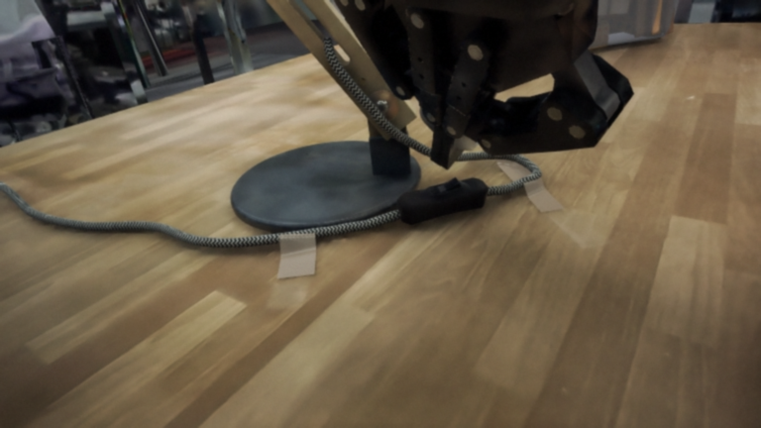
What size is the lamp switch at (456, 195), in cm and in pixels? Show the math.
Physical size ≈ 6.2 cm
Opposite edges: (398, 210), (488, 187)
Size in the image = √((488 − 398)² + (210 − 187)²) = 93 px
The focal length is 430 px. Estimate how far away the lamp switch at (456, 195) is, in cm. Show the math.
Distance = focal length × physical size / size in the image = 430 × 6.2 / 93 = 28.7 cm
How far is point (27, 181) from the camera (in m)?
0.415
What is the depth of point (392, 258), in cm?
25.3
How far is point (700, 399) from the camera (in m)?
0.159
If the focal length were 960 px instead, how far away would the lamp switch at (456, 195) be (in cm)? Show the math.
Distance = focal length × physical size / size in the image = 960 × 6.2 / 93 = 64.0 cm
